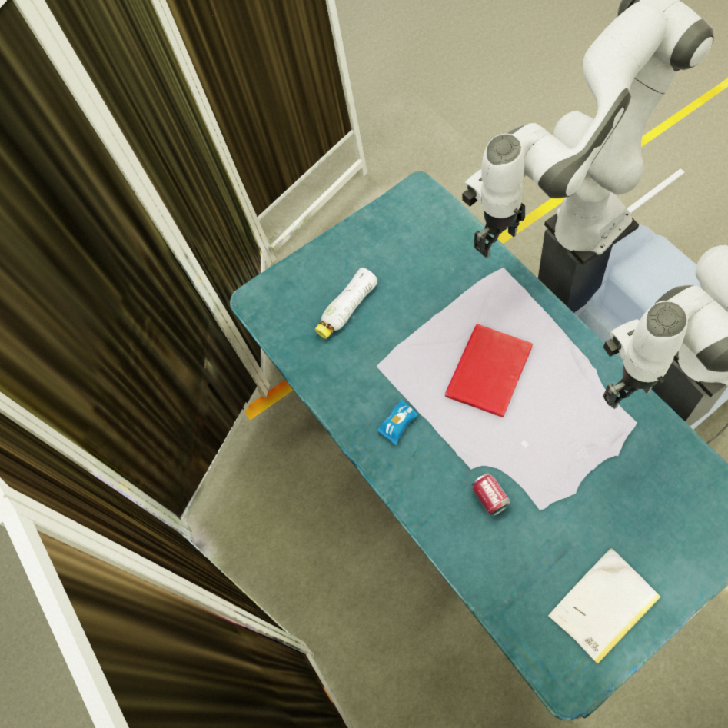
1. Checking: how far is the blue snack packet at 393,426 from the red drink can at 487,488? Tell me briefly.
Straight line: 29 cm.
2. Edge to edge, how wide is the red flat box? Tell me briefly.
I'd say 16 cm.
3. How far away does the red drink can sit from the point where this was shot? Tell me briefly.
Its depth is about 186 cm.
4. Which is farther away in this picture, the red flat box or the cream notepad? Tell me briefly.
The red flat box is the more distant one.
